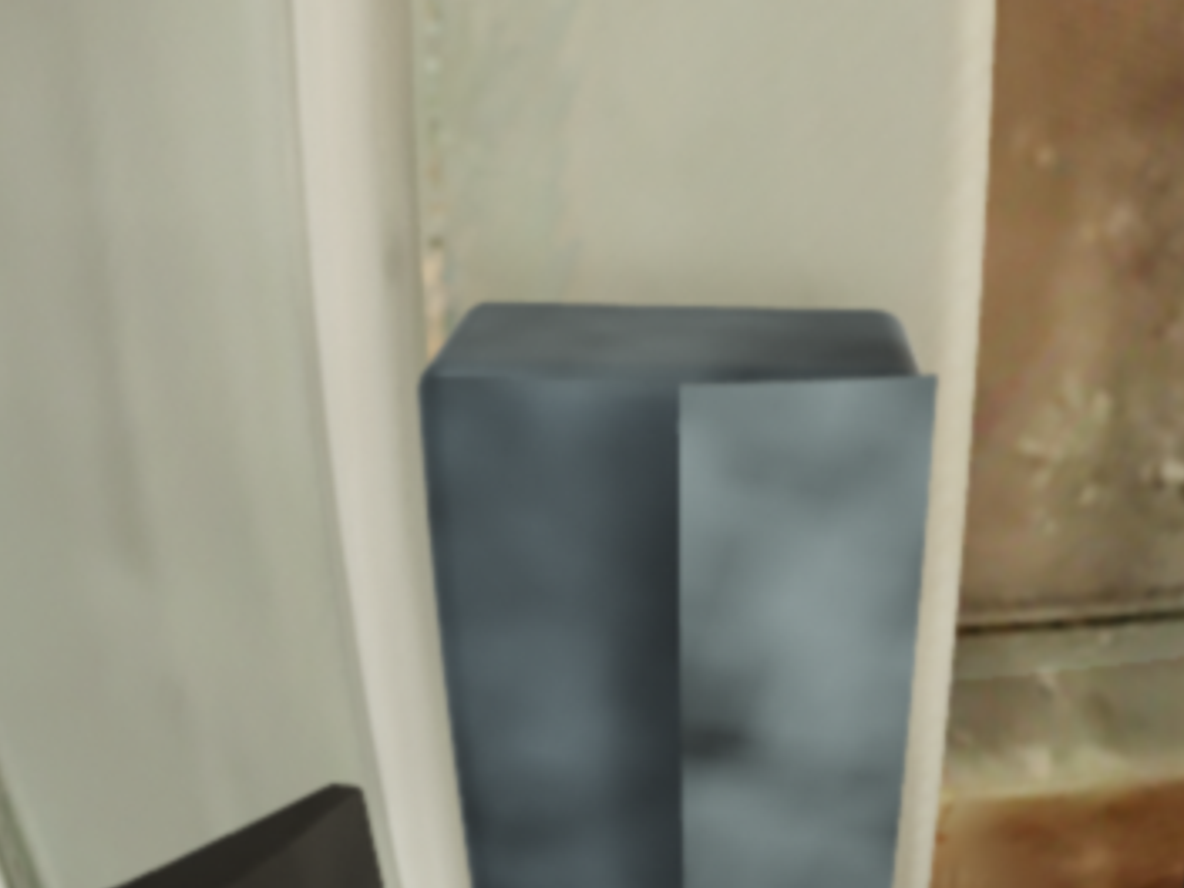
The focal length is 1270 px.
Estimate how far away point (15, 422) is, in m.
0.148
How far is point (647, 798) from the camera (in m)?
0.135
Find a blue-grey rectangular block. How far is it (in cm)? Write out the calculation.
Location: (590, 512)
Edge pixels: (440, 647), (914, 658)
Apparent span = √((914 - 440)² + (658 - 647)²) = 474 px
Actual span ≈ 5.1 cm
Distance from the camera = focal length × actual span / apparent span = 1270 × 5.1 / 474 = 13.7 cm
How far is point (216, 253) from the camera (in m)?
0.142
